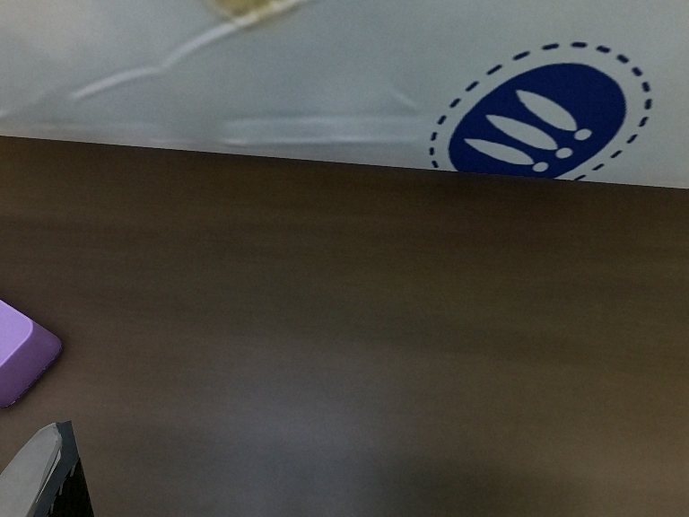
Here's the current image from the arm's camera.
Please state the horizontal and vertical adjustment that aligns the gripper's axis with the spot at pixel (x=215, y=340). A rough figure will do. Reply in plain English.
The sideways and vertical offset from the gripper's axis to the spot at pixel (x=215, y=340) is 9 cm to the left and 8 cm down.
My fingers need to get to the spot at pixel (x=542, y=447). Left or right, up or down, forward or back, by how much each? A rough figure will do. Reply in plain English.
It needs 10 cm to the right, 12 cm down and 11 cm forward.
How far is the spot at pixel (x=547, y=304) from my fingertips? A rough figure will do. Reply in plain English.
Close to 22 cm.
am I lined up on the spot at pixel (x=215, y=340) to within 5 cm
nope
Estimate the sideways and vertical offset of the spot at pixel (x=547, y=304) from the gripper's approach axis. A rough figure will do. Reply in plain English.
The in-plane displacement from the gripper axis to the spot at pixel (x=547, y=304) amounts to 12 cm to the right and 7 cm down.
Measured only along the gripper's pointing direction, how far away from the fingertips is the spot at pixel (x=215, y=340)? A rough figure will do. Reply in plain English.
Around 16 cm to go.
